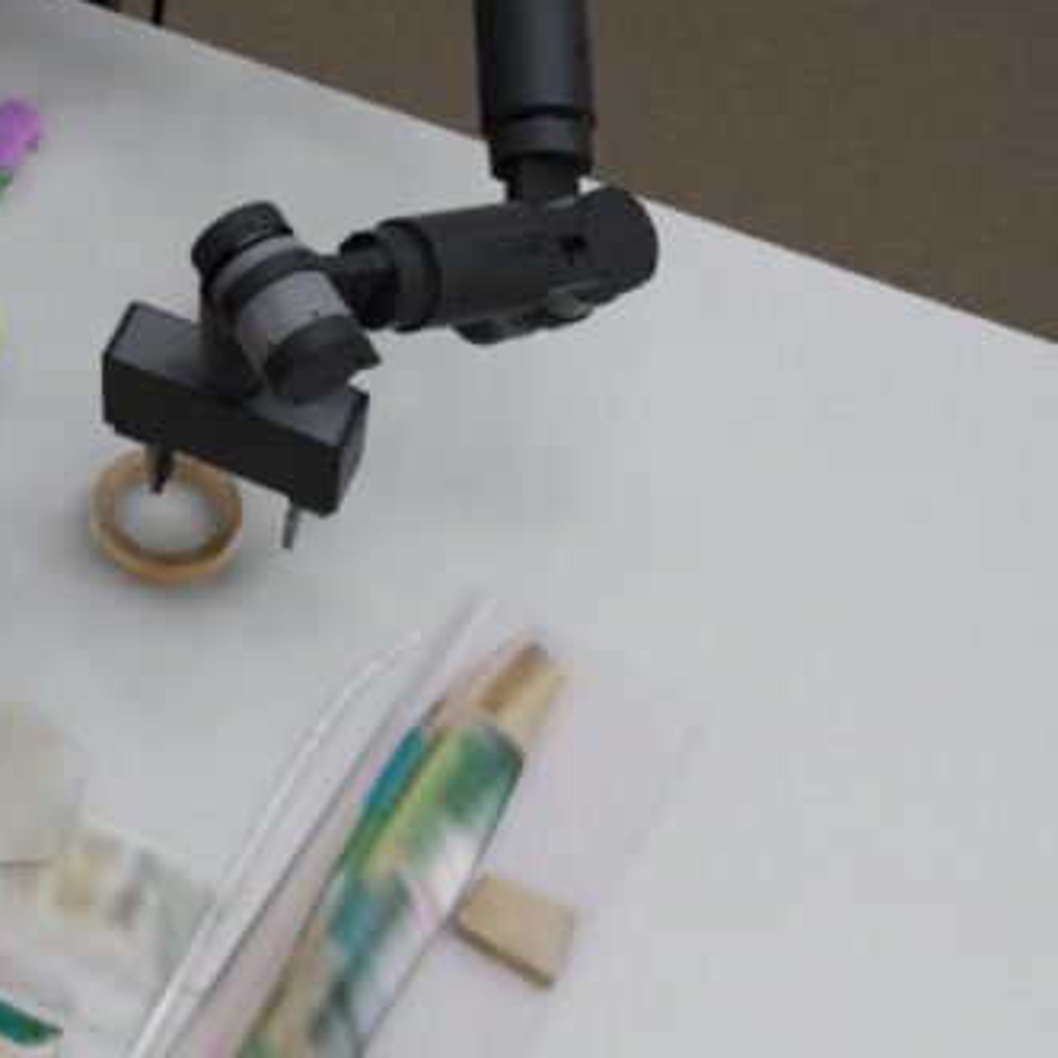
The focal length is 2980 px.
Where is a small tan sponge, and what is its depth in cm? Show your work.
Location: (508, 932)
Endpoints: (465, 904), (563, 953)
Span in pixels = √((563 − 465)² + (953 − 904)²) = 110 px
True span ≈ 6.4 cm
Depth = focal length × true span ÷ span in pixels = 2980 × 6.4 ÷ 110 = 173.4 cm
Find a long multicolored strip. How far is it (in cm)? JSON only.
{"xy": [441, 782], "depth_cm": 185.3}
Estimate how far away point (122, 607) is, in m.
1.93
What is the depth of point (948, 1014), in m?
1.80
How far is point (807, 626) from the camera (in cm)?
197.4
